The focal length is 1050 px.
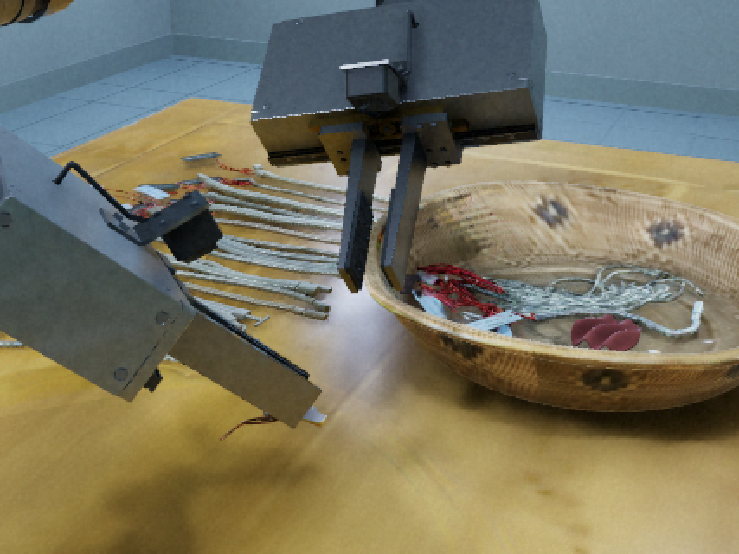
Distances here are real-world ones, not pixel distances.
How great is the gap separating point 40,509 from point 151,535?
0.197 ft

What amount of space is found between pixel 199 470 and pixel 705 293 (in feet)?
1.251

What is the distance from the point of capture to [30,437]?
56.6 centimetres

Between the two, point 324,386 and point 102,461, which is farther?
point 324,386

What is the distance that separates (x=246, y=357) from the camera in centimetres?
48.8

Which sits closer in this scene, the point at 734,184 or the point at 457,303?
the point at 457,303

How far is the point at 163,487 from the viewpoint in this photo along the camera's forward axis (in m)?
0.526

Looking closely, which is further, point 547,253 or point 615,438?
point 547,253

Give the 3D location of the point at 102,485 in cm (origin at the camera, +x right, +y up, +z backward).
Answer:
(-13.4, -10.5, -52.6)

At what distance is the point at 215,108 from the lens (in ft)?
3.981

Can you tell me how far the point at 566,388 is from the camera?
22.58 inches

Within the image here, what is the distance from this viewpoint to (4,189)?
14.74 inches

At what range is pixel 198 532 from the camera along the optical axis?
493 millimetres

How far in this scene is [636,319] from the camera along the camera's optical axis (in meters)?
0.694

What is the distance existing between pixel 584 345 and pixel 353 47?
235 mm

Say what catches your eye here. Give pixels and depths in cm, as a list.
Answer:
- dark pinkish-red cloth (622, 340): 65.9 cm
- silver chain bracelet (696, 317): 68.5 cm

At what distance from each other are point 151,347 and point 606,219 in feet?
1.552

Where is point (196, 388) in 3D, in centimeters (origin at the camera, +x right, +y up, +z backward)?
(-10.2, -6.6, -61.7)
